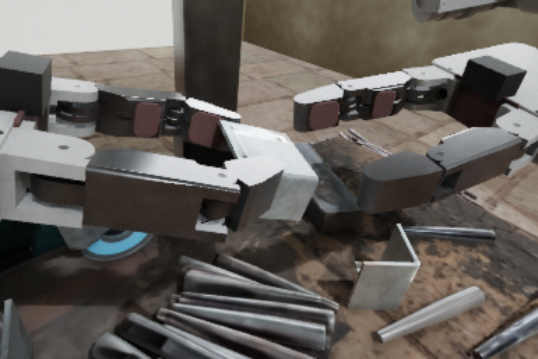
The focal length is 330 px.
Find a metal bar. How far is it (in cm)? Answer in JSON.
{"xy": [231, 305], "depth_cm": 33.3}
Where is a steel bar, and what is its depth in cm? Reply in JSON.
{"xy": [467, 235], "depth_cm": 48.1}
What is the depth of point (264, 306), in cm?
32.9
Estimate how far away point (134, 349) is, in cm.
27.8
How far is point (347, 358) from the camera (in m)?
0.33
